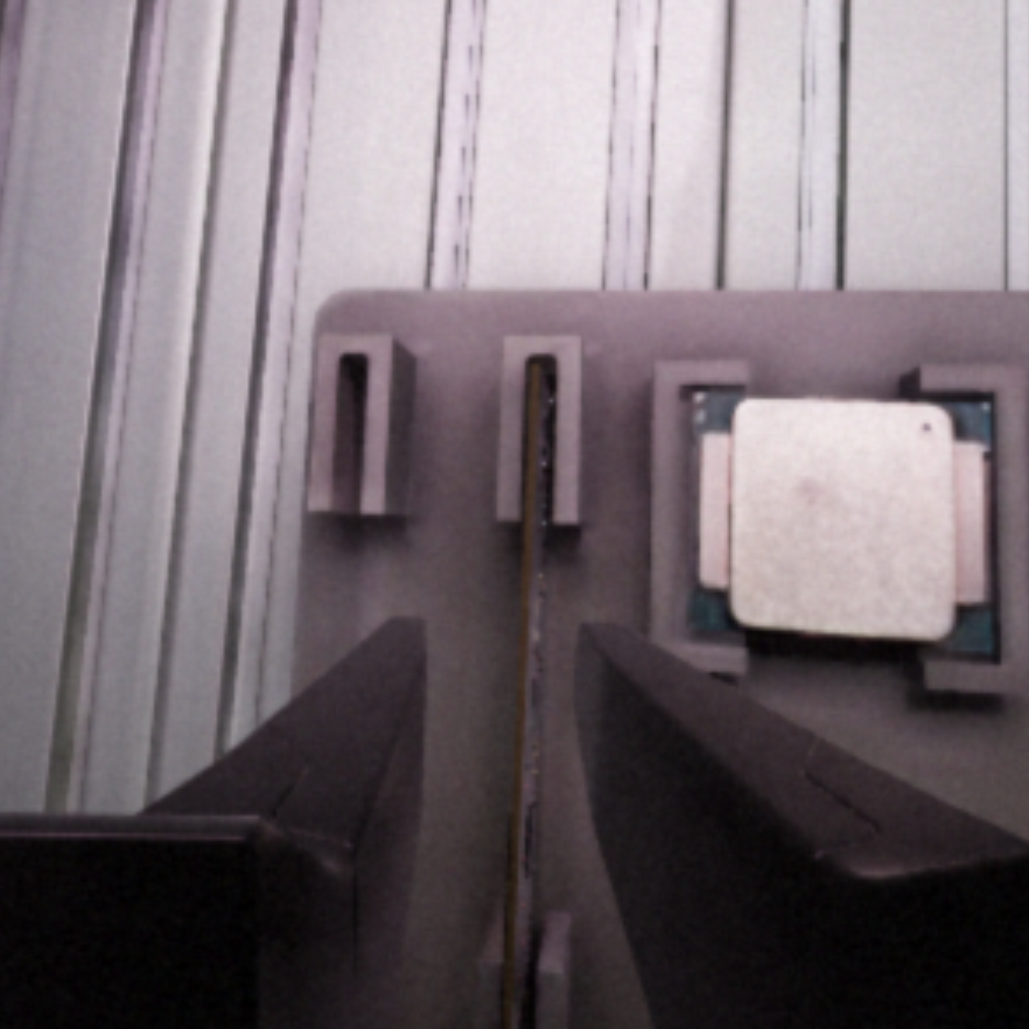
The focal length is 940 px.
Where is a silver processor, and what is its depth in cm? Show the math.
Location: (855, 484)
Edge pixels: (836, 639), (845, 399)
Apparent size = sqrt((845 - 836)**2 + (639 - 399)**2) = 240 px
Real size ~ 4.3 cm
Distance = focal length * real size / apparent size = 940 * 4.3 / 240 = 16.8 cm
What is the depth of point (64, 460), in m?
0.223
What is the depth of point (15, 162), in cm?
23.6
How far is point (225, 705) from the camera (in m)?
0.212
